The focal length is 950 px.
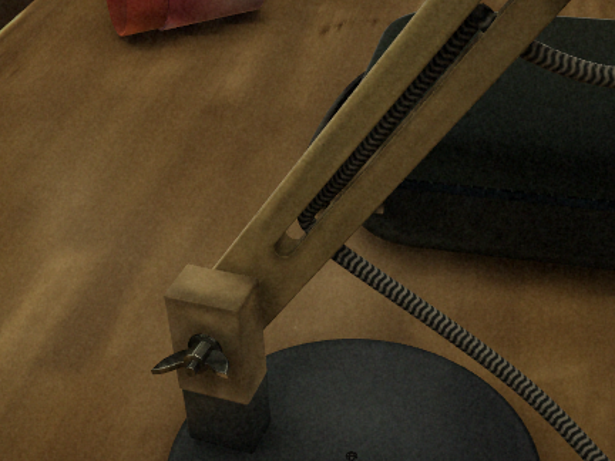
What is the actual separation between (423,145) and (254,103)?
369 millimetres

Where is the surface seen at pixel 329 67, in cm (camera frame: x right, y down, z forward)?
(1.6, -11.9, 69.1)

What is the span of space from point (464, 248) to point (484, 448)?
5.36 inches

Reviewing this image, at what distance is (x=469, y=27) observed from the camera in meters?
0.271

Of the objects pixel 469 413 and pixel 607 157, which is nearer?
pixel 469 413

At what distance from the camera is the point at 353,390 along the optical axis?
0.407m

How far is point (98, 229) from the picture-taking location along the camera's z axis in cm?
53.2

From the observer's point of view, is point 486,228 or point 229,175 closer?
point 486,228

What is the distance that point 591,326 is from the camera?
45.0 cm

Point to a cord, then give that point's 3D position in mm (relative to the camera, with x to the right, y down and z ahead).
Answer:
(571,428), at (93, 70, 333)

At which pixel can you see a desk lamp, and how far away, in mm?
(286, 400), 404 mm

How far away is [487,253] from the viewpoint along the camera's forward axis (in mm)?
488

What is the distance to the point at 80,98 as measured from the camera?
666mm

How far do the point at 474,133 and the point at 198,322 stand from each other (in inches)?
7.18

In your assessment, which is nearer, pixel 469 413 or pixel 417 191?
pixel 469 413

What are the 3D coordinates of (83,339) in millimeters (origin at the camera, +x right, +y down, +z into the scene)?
(-108, 53, 456)

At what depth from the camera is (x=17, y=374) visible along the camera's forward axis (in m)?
0.438

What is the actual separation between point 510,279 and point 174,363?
205 mm

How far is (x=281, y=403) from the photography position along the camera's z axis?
0.402 m
